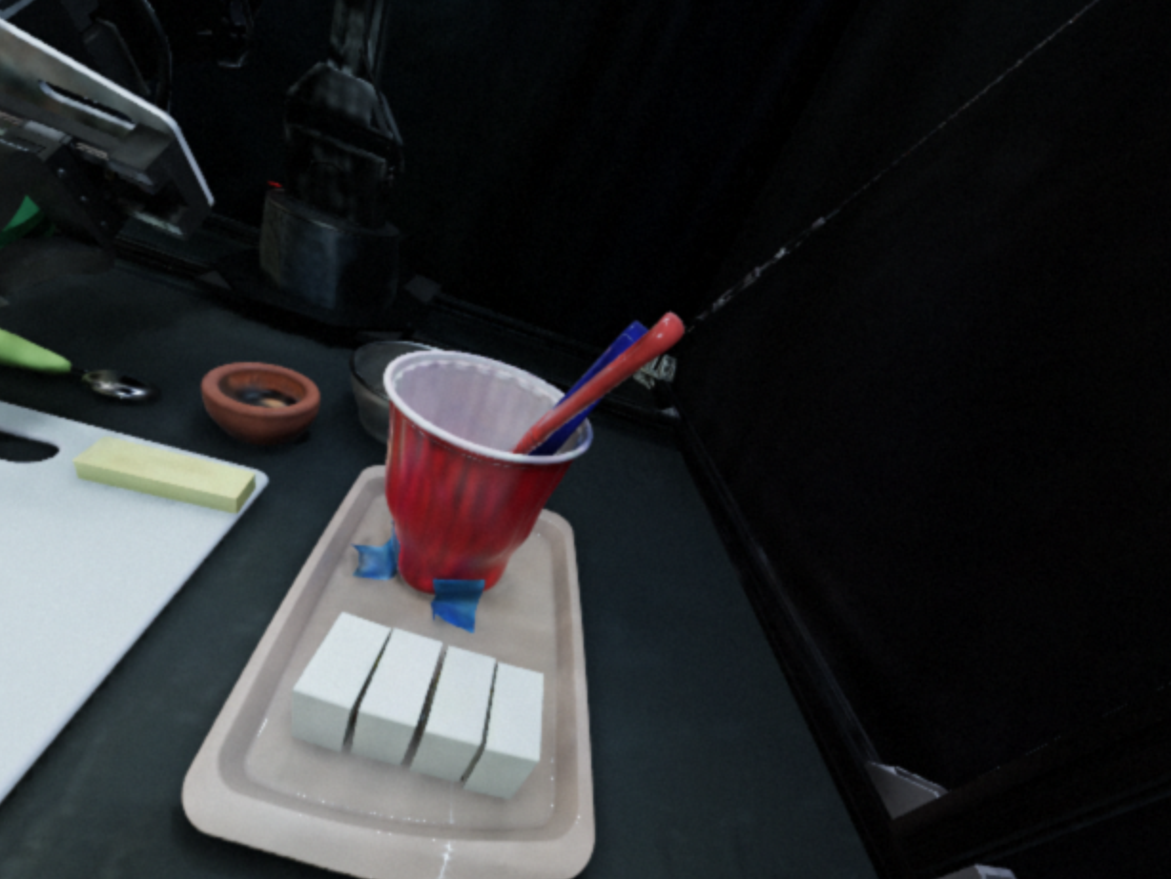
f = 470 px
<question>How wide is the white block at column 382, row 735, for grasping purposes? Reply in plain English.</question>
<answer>About 2.1 cm across.</answer>
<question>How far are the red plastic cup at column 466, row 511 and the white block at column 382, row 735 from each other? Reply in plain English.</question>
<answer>They're about 9.2 cm apart.</answer>
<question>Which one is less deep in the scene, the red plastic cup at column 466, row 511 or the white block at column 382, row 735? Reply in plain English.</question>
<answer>The white block, I think.</answer>
